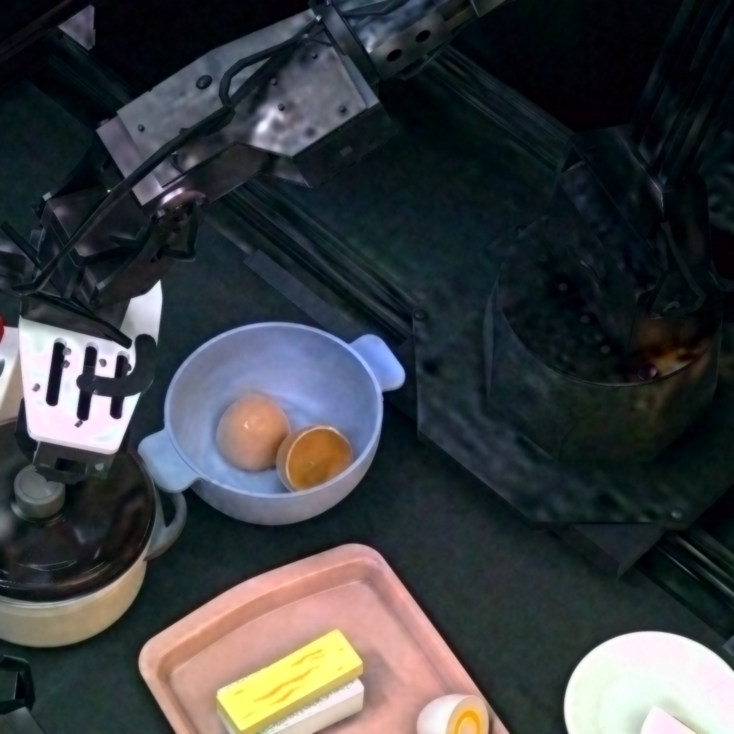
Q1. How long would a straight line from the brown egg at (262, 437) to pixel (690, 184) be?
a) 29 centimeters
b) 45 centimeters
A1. a

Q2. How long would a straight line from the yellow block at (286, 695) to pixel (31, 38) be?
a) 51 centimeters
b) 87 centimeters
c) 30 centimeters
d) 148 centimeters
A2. a

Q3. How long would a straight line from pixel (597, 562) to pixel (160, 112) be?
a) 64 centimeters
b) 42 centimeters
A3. b

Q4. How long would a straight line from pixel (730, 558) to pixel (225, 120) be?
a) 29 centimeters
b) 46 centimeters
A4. b

